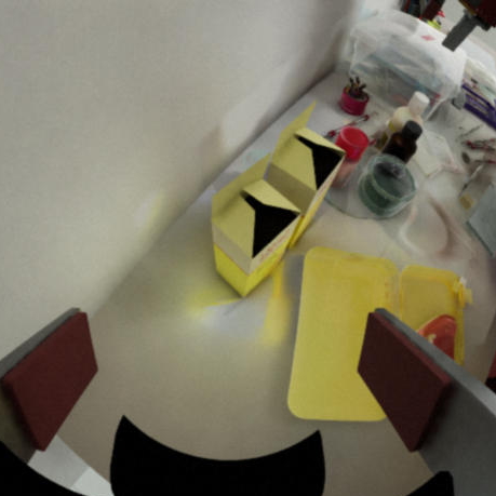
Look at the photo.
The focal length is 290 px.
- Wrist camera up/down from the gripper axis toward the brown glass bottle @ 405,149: Up
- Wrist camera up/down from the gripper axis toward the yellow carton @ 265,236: Up
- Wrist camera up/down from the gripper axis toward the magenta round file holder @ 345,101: Up
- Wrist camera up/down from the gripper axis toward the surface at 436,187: Up
